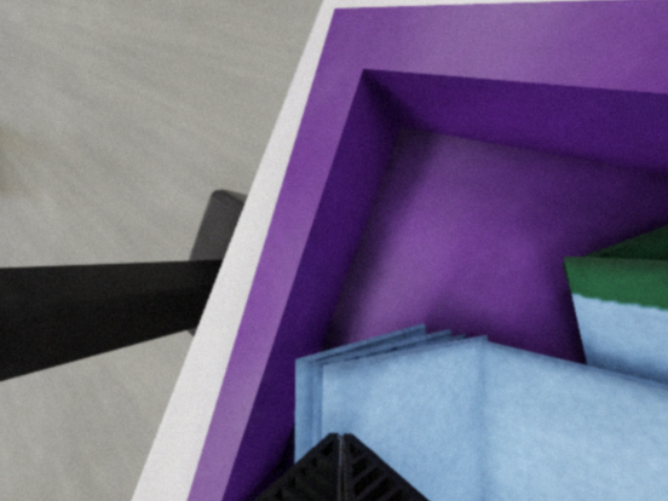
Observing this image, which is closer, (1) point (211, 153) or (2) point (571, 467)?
(2) point (571, 467)

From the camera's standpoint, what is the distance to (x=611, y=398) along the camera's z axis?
0.095 metres

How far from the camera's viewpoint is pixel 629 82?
69 millimetres

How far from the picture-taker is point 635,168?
0.108m

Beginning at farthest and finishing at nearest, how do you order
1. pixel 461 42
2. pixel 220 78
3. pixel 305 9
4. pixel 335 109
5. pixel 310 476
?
pixel 220 78, pixel 305 9, pixel 335 109, pixel 461 42, pixel 310 476

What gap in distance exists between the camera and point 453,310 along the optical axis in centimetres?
13.9

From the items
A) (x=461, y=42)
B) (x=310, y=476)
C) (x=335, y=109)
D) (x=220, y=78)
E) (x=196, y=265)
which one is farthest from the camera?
(x=220, y=78)

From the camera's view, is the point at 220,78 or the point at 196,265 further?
the point at 220,78

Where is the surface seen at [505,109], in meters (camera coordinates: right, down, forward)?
(0.061, -0.050, 0.098)

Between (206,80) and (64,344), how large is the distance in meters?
1.356

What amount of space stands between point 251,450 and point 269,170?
17.5cm

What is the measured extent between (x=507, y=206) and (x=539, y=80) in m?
0.062

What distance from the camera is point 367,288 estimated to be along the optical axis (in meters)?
0.161

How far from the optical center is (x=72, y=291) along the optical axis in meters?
0.550

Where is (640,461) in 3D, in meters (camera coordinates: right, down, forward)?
(0.102, 0.071, 0.091)

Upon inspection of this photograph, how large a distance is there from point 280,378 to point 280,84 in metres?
1.296

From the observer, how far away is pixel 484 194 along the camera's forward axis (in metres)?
0.133

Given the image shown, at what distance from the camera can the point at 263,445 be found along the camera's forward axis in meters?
0.157

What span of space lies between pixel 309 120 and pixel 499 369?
133mm

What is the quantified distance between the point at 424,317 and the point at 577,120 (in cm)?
10.1

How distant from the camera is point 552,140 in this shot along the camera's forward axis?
4.28 inches

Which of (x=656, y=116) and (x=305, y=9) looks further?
(x=305, y=9)

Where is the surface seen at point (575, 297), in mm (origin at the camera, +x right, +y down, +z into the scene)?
(90, 17, 102)
